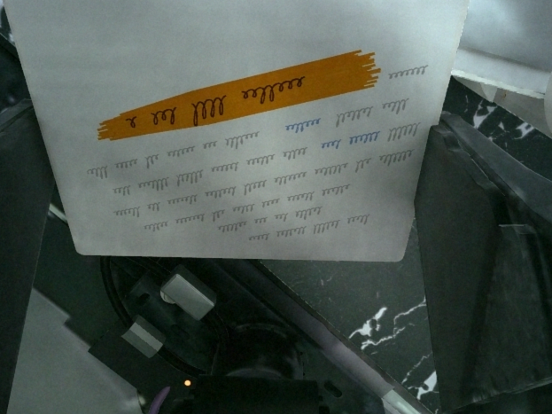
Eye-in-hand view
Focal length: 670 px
What's the camera's distance to the point at <361, 104>?
Options: 6.9 cm | 23.1 cm | 3.8 cm | 12.7 cm
Answer: 12.7 cm
Estimate the true distance between the point at <328, 171> and the point at <501, 11>.
Options: 22.5 cm | 11.2 cm
Answer: 22.5 cm
Could you check if the point at <467, 238> is closer to the camera than 4 cm?
Options: No | Yes
Answer: No
how far away is the point at <467, 238> from the point at <188, 324>
Options: 37.7 cm | 79.9 cm
Answer: 37.7 cm
